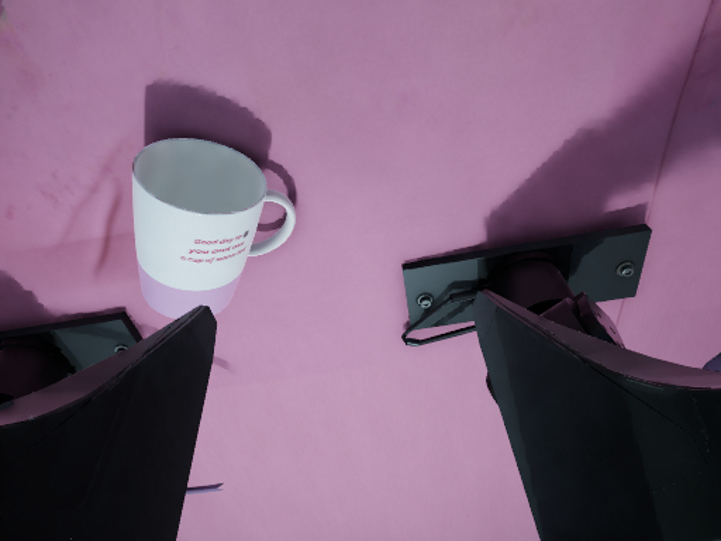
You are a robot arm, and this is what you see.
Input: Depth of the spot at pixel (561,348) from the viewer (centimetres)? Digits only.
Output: 9.6
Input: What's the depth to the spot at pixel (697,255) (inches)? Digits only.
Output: 16.8
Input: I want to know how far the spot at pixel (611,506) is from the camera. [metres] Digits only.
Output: 0.083
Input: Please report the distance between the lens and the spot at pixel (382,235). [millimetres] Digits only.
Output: 378
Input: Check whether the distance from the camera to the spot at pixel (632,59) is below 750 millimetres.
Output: Yes
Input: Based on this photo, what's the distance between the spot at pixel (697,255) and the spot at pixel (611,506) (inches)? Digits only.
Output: 17.4
